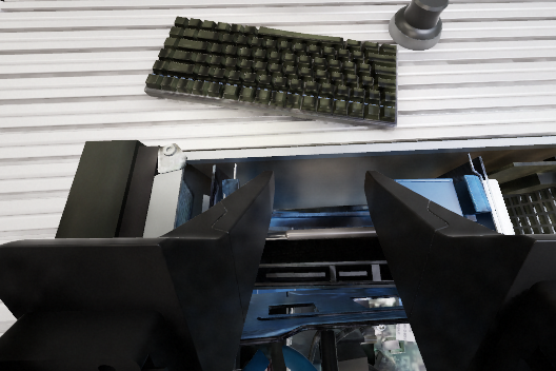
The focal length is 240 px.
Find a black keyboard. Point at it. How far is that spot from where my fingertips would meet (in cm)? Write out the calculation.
Where the fingertips would meet: at (324, 181), depth ≈ 11.2 cm
Black keyboard: at (344, 84), depth ≈ 29.5 cm
Forward = object depth - fingertip depth = 29.5 - 11.2 = 18.3 cm
Right of the fingertips ≈ 3.5 cm
Down from the fingertips ≈ -9.8 cm
Total distance = √(forward² + right² + down²) = √(18.3² + 3.5² + (-9.8)²) = 21.1 cm
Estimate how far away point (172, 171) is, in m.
0.093
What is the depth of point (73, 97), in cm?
30.0
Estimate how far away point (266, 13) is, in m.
0.360
